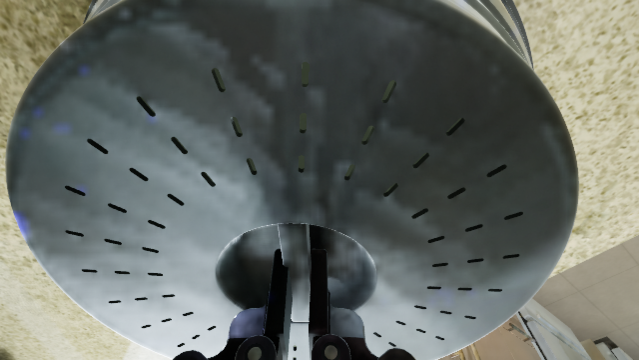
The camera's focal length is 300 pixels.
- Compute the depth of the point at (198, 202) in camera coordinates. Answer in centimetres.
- In this image, the depth of the point at (198, 202) is roughly 10.0cm.
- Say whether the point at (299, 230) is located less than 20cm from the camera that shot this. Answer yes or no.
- Yes.
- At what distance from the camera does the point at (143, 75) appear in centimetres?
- Relative to the camera, the point at (143, 75) sits at a depth of 7.6cm.
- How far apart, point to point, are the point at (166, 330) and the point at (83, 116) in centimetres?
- The straight-line distance between the point at (166, 330) and the point at (83, 116) is 11.4cm.
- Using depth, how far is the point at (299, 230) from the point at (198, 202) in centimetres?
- The distance separating the point at (299, 230) and the point at (198, 202) is roughly 3.5cm.
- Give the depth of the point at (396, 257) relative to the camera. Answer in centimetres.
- Relative to the camera, the point at (396, 257) sits at a depth of 11.5cm.
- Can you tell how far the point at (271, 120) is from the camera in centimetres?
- The range from the camera to the point at (271, 120) is 8.2cm.
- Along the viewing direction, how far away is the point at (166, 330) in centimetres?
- The point at (166, 330) sits 14.9cm from the camera.
